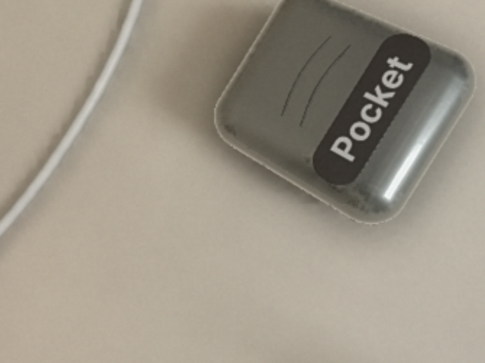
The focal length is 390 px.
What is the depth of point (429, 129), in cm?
7.3
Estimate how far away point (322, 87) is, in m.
0.079
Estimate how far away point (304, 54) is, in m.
0.081
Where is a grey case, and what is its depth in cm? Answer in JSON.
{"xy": [340, 143], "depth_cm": 7.6}
